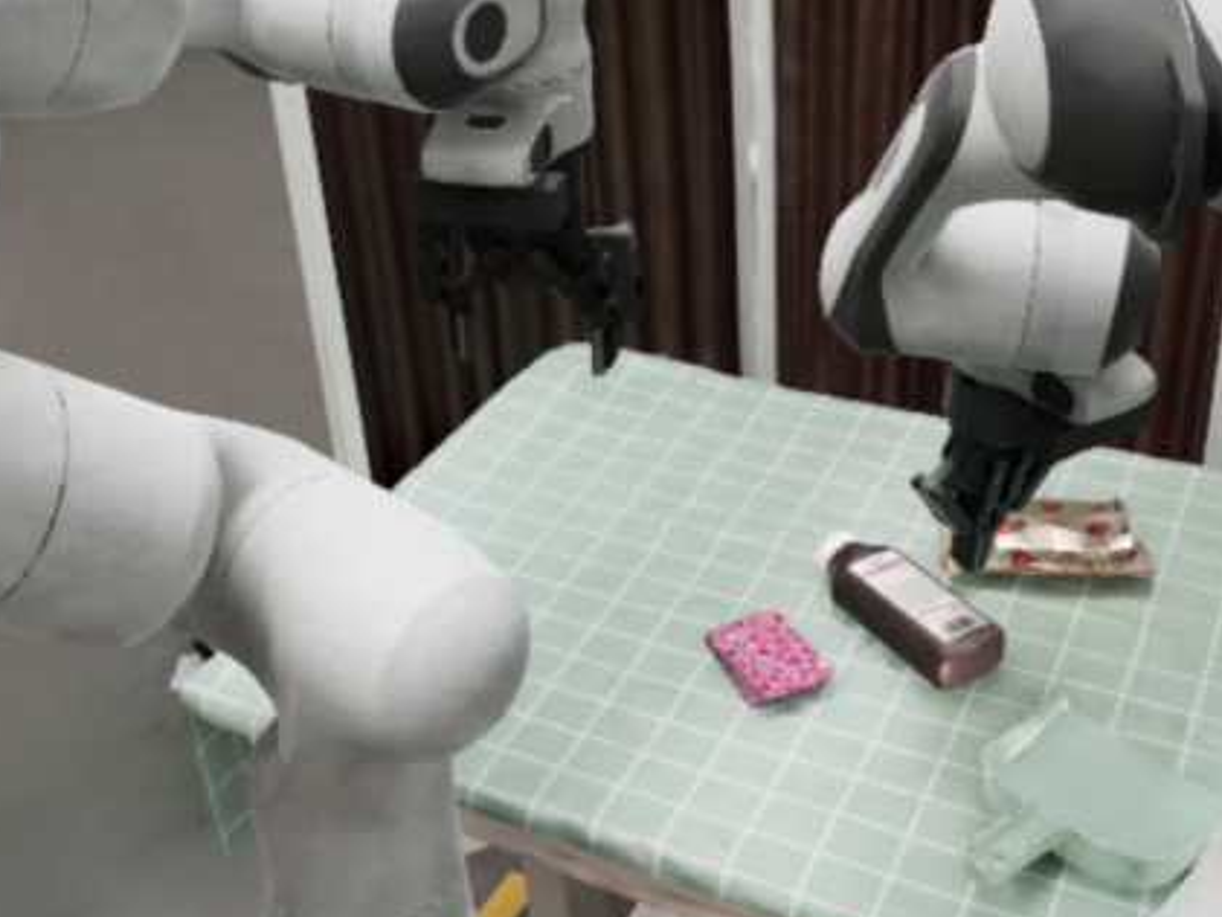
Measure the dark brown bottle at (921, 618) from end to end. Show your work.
Actual span ≈ 14.6 cm
Endpoints: (839, 550), (986, 673)
Span in pixels = √((986 - 839)² + (673 - 550)²) = 192 px
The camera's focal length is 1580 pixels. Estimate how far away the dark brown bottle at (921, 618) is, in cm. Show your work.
Depth = focal length · actual span / span in pixels = 1580 · 14.6 / 192 = 120.1 cm
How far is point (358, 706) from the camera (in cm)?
68.8
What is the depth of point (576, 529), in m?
1.37
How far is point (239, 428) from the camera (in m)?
0.77
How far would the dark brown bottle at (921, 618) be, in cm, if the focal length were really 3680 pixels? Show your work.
Depth = focal length · actual span / span in pixels = 3680 · 14.6 / 192 = 279.8 cm
